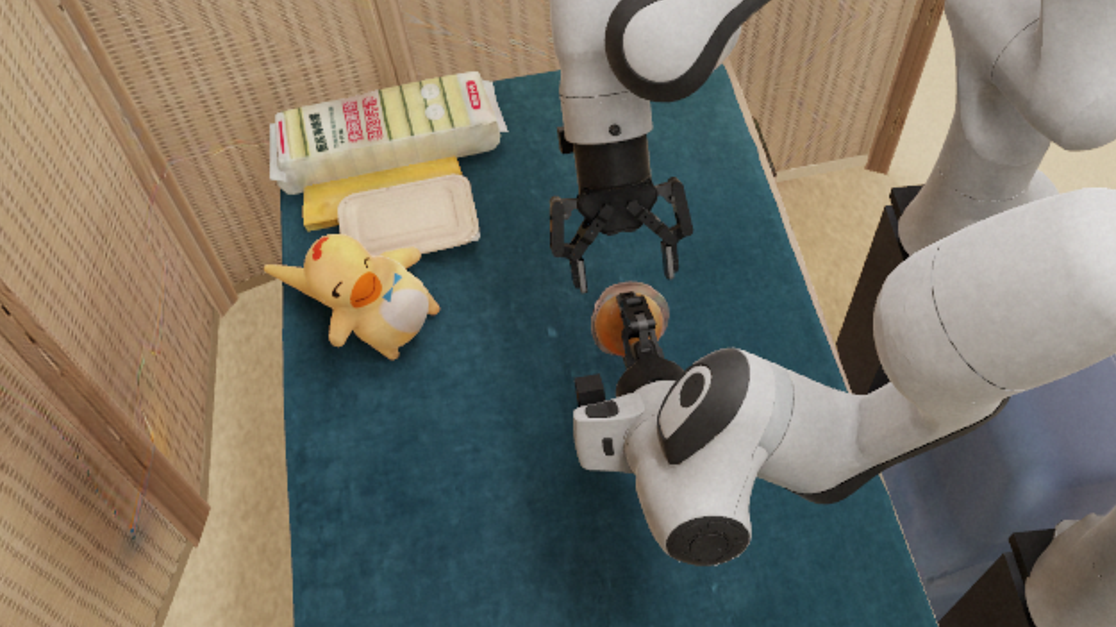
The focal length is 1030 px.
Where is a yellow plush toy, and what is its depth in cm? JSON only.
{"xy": [374, 297], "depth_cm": 128.5}
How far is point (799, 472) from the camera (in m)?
0.86
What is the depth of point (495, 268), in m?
1.42
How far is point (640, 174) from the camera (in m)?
1.02
